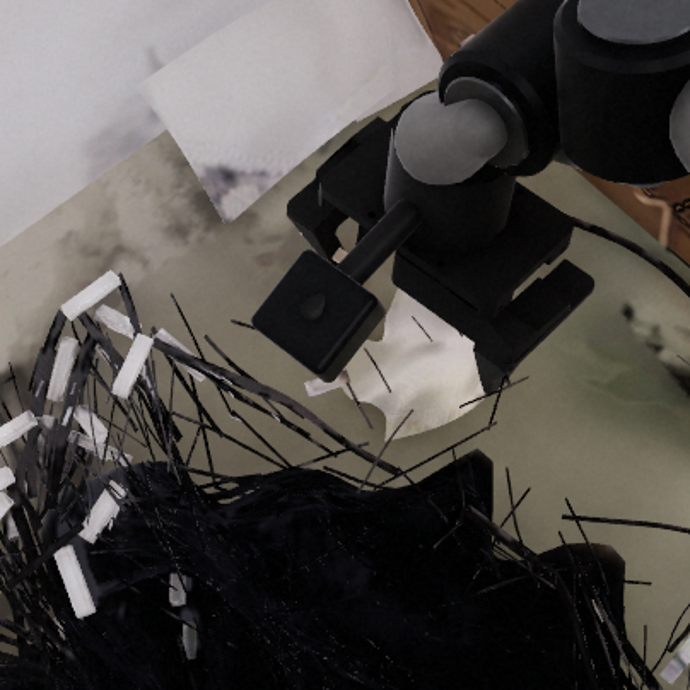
shallower of the surface at (513, 653) and the white paper sheet at (251, 128) ... the surface at (513, 653)
camera-nearest of the surface at (643, 76) and the surface at (260, 12) ... the surface at (643, 76)
straight-line distance the white paper sheet at (251, 128) to the surface at (86, 552) ... 277 mm
the surface at (460, 166) depth ... 707 mm
the surface at (419, 149) → the surface at (260, 12) length ... 227 mm
the surface at (492, 82) distance from lens ... 678 mm
distance between the surface at (643, 76) and the surface at (513, 653) ... 239 mm
the surface at (492, 82) to the surface at (460, 166) dist ... 43 mm
